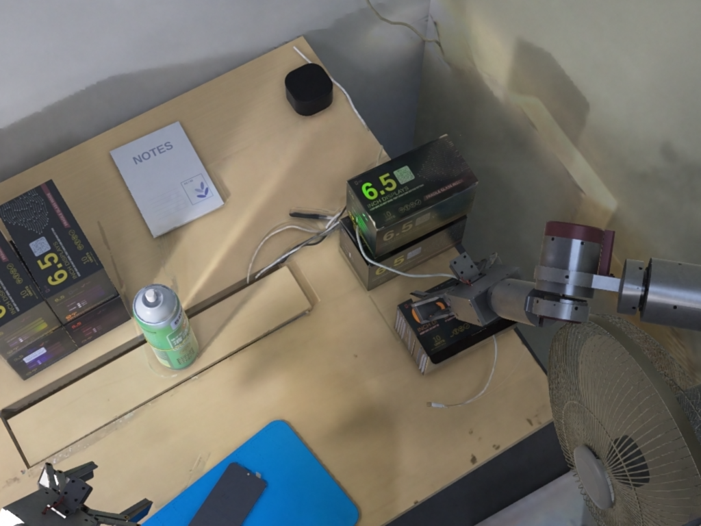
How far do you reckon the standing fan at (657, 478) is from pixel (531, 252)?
I get 0.87 meters.

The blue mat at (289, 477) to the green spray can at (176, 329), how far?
Around 0.29 meters.

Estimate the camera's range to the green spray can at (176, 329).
1.46 meters.

